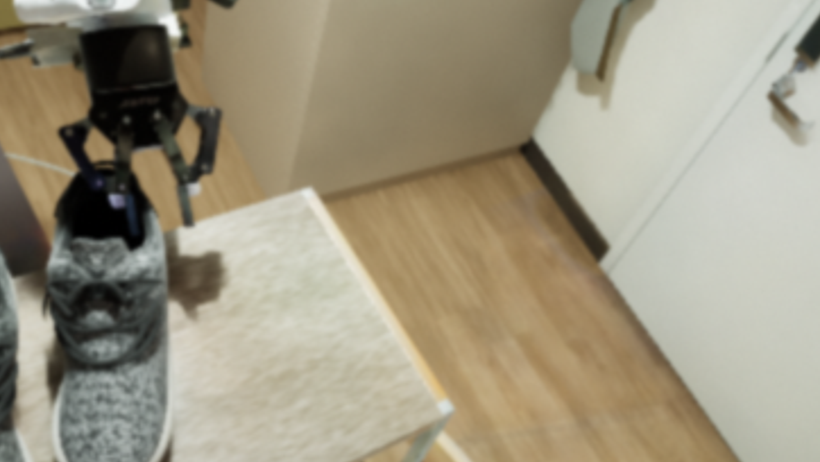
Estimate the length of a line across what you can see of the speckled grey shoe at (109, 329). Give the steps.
Actual span ~ 9.1 cm
Edges: (57, 333), (167, 325)
Span in pixels = sqrt((167 - 57)**2 + (333 - 325)**2) = 110 px
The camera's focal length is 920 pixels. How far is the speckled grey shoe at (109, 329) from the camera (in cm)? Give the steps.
Depth = focal length * actual span / span in pixels = 920 * 9.1 / 110 = 76.1 cm
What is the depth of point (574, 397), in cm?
265.9
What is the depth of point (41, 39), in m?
0.813
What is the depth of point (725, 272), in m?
2.506
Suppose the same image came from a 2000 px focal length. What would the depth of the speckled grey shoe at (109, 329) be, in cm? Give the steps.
Depth = focal length * actual span / span in pixels = 2000 * 9.1 / 110 = 165.5 cm
